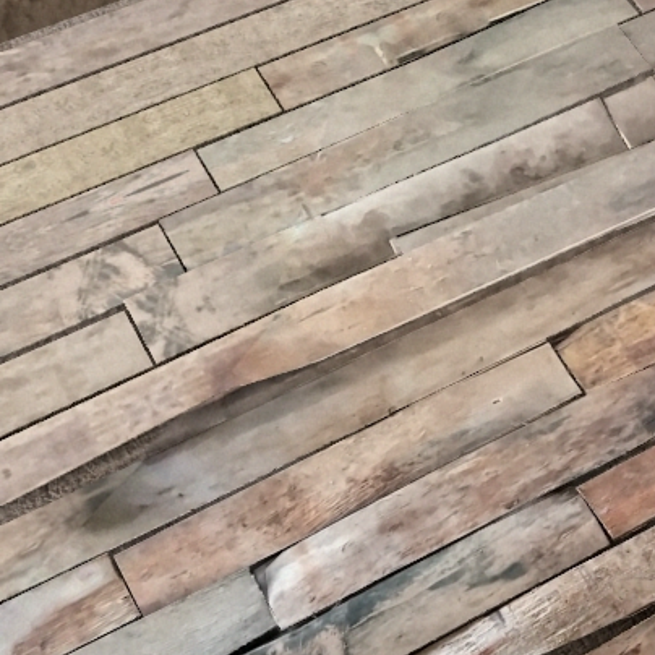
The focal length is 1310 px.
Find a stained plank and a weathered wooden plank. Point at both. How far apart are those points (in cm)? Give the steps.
Stained plank: at (313, 649), depth ≈ 129.2 cm
Weathered wooden plank: at (380, 545), depth ≈ 134.6 cm
Offset across the image ≈ 11.4 cm
Depth offset = 134.6 - 129.2 = 5.4 cm
Distance = sqrt(offset across the image^2 + depth offset^2) = sqrt(11.4^2 + 5.4^2) = 12.6 cm
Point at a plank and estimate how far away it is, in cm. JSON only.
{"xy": [23, 124], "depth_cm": 157.1}
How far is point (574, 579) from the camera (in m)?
1.346
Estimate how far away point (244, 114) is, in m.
1.597
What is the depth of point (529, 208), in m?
1.535
